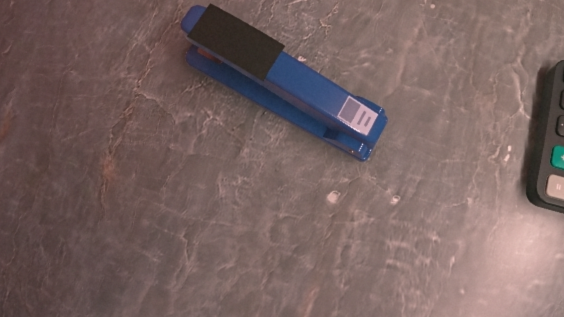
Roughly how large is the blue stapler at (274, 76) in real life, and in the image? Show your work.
True size ≈ 14.9 cm
Endpoints: (180, 23), (379, 136)
Size in pixels = sqrt((379 - 180)^2 + (136 - 23)^2) = 229 px
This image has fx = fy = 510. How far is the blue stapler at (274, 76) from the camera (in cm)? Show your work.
Depth = focal length * true size / size in pixels = 510 * 14.9 / 229 = 33.2 cm
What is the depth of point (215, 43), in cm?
31.9
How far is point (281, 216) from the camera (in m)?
0.341
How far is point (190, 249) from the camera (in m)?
0.329
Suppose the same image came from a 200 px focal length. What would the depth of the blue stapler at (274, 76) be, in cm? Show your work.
Depth = focal length * true size / size in pixels = 200 * 14.9 / 229 = 13.0 cm
